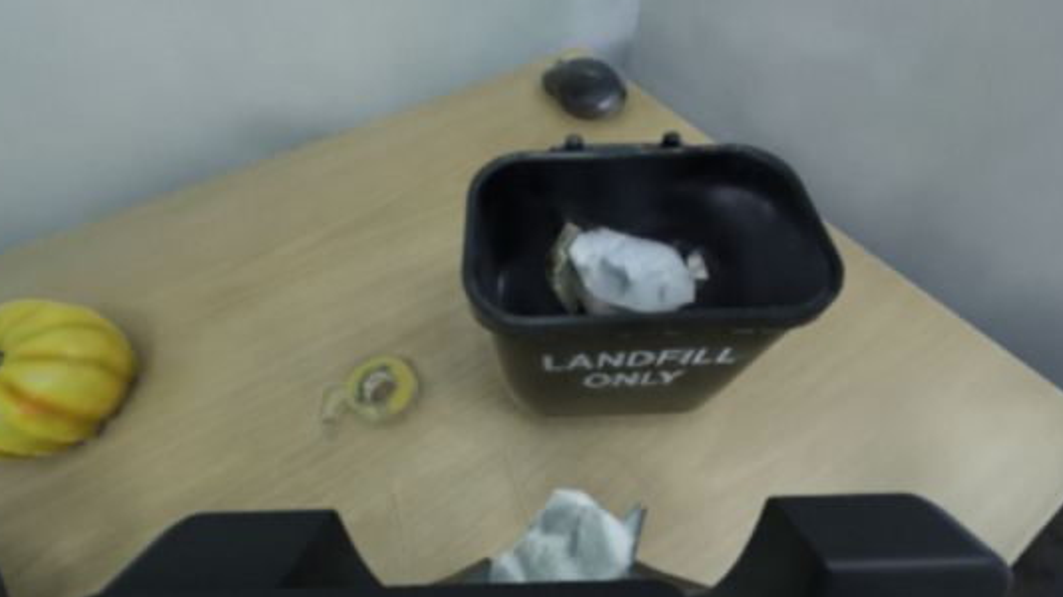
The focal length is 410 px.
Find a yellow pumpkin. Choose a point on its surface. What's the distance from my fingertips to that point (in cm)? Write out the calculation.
Where the fingertips would meet: at (552, 567), depth ≈ 14.9 cm
Yellow pumpkin: at (32, 361), depth ≈ 29.6 cm
Forward = object depth − fingertip depth = 29.6 − 14.9 = 14.7 cm
Right of the fingertips ≈ -37.0 cm
Down from the fingertips ≈ -7.0 cm
Distance = √(forward² + right² + down²) = √(14.7² + (-37.0)² + (-7.0)²) = 40.4 cm
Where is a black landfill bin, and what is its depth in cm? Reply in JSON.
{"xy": [651, 369], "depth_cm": 24.6}
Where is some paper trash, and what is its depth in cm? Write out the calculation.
Location: (556, 277)
Opposite edges: (561, 234), (567, 312)
Apparent size = √((567 − 561)² + (312 − 234)²) = 78 px
True size ≈ 5.6 cm
Distance from the camera = focal length × true size ÷ apparent size = 410 × 5.6 ÷ 78 = 29.4 cm
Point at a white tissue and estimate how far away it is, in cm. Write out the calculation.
Location: (641, 281)
Opposite edges: (567, 273), (686, 268)
Apparent size = √((686 − 567)² + (273 − 268)²) = 119 px
True size ≈ 8.6 cm
Distance from the camera = focal length × true size ÷ apparent size = 410 × 8.6 ÷ 119 = 29.6 cm
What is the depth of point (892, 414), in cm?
33.9
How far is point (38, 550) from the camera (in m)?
0.294
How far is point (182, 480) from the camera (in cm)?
31.7
